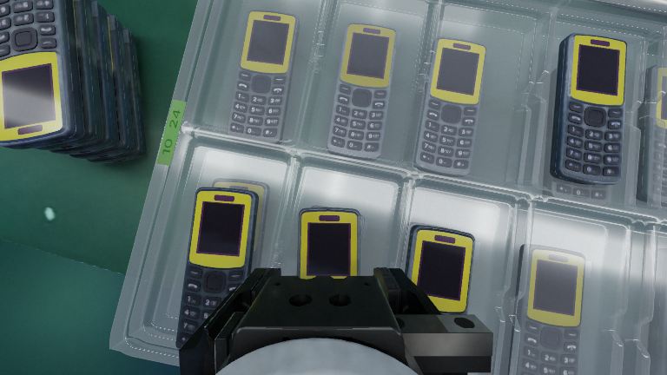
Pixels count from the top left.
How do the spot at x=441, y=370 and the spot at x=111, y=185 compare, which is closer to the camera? spot at x=441, y=370
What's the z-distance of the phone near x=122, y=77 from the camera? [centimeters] 19.6
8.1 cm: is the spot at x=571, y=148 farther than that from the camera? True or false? true
